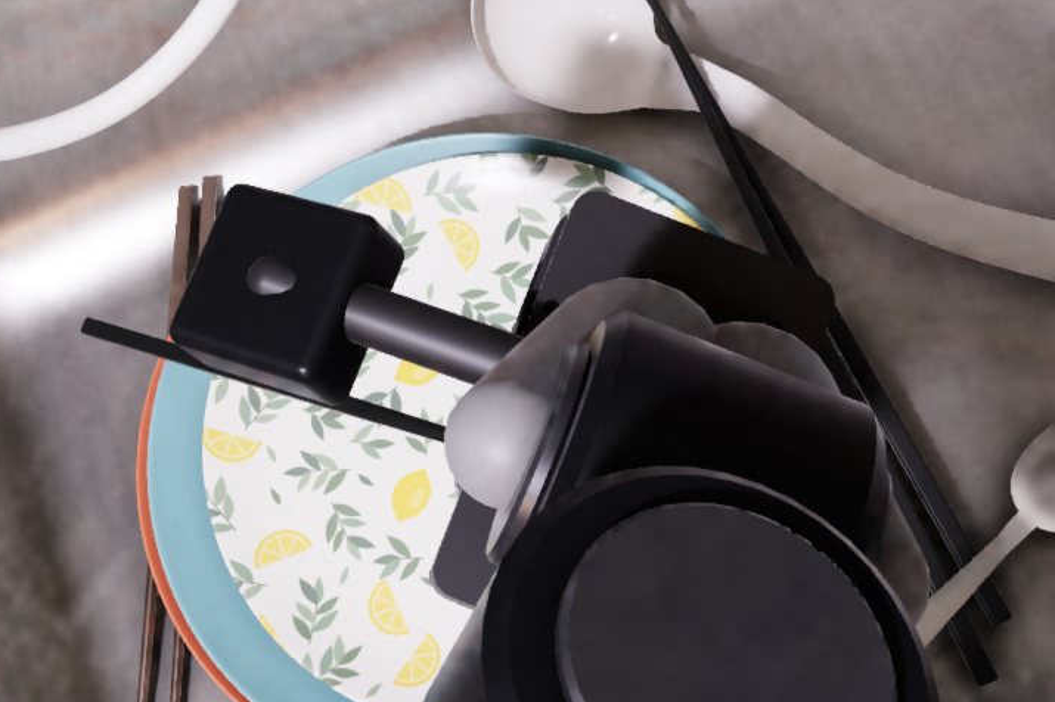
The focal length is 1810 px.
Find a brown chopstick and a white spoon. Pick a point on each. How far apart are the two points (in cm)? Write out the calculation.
Brown chopstick: pixel (183, 198), depth ≈ 68.7 cm
White spoon: pixel (562, 27), depth ≈ 66.8 cm
Gap in the image plane ≈ 15.4 cm
Depth gap = 68.7 - 66.8 = 1.9 cm
Straight-line distance = √(gap in the image plane² + depth gap²) = √(15.4² + 1.9²) = 15.5 cm
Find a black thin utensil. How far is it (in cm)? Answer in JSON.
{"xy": [853, 350], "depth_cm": 60.3}
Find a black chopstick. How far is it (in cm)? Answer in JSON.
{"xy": [744, 188], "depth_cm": 62.1}
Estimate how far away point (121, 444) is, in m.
0.678
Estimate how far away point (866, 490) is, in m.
0.290
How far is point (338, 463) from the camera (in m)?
0.624
